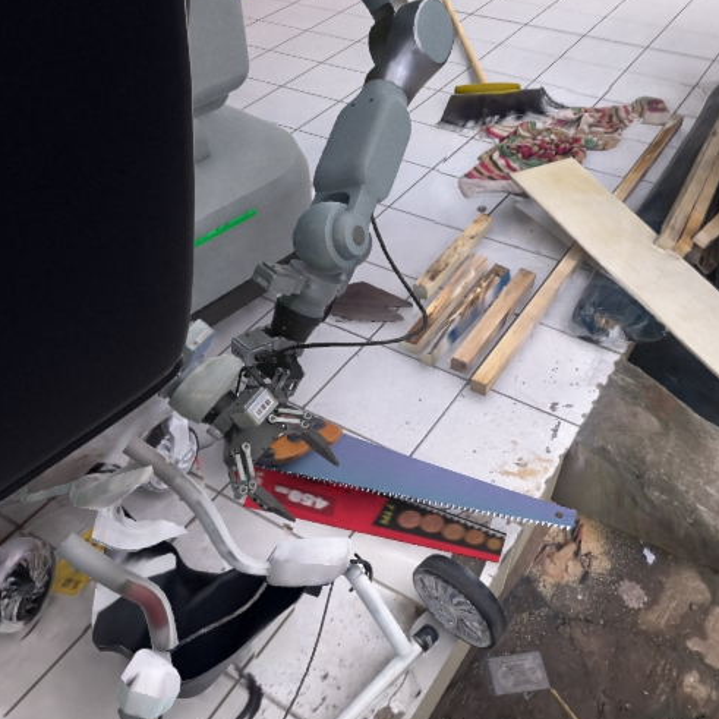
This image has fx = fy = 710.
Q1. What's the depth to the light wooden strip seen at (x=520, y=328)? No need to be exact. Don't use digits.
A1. one hundred twenty-three centimetres

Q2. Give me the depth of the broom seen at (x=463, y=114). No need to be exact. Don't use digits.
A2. one hundred eighty-eight centimetres

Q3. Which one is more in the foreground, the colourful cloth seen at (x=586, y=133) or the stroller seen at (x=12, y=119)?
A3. the stroller

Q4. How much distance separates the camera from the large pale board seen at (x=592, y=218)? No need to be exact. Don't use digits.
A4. one hundred forty-two centimetres

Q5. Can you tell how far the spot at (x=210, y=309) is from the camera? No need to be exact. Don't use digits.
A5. one hundred twenty centimetres

